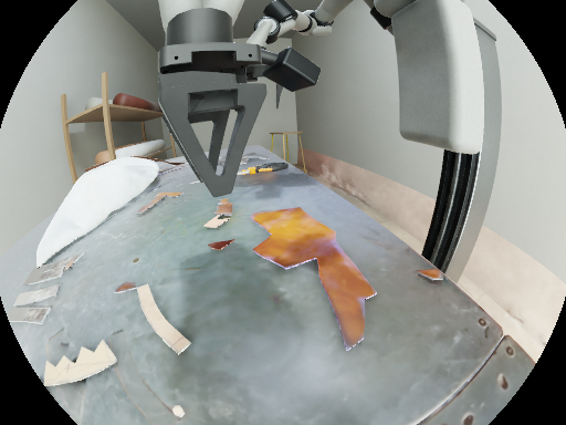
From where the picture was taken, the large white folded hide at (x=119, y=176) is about 35.8 centimeters away.
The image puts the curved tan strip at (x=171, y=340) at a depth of 10.4 centimeters.
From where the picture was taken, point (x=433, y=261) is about 40.2 centimeters away.
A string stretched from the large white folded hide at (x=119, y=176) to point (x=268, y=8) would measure 50.8 centimeters.
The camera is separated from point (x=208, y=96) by 10.3 centimeters.
